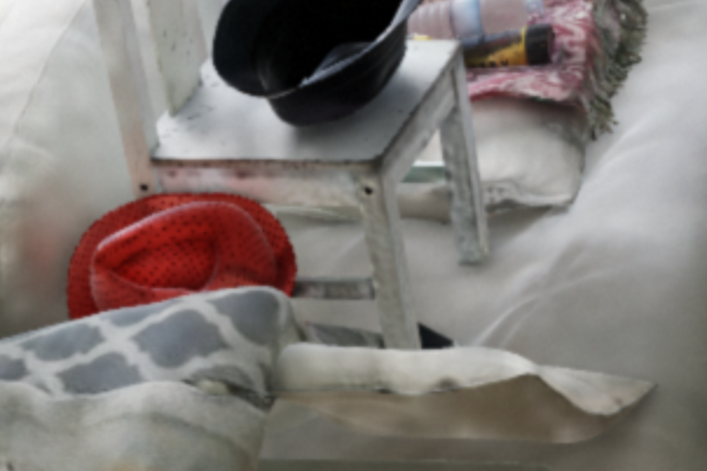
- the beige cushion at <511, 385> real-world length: 0.39 m
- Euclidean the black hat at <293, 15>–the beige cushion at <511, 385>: 0.63 m
